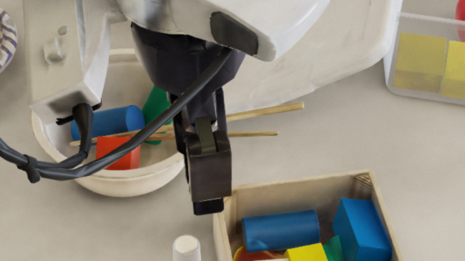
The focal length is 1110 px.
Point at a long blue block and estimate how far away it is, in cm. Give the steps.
Position in the image: (363, 239)
Edge pixels: (341, 245), (384, 230)
Apparent size = √((384 - 341)² + (245 - 230)²) = 46 px
Actual size ≈ 3.6 cm
Distance = focal length · actual size / apparent size = 1110 · 3.6 / 46 = 86.9 cm
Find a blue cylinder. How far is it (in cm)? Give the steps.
Position in the image: (262, 239)
Edge pixels: (242, 236), (318, 227)
Apparent size = √((318 - 242)² + (236 - 227)²) = 77 px
Actual size ≈ 6.1 cm
Distance = focal length · actual size / apparent size = 1110 · 6.1 / 77 = 87.9 cm
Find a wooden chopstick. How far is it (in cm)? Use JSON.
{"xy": [247, 115], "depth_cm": 91.9}
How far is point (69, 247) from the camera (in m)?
0.914
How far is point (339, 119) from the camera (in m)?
1.014
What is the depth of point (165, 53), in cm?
67.8
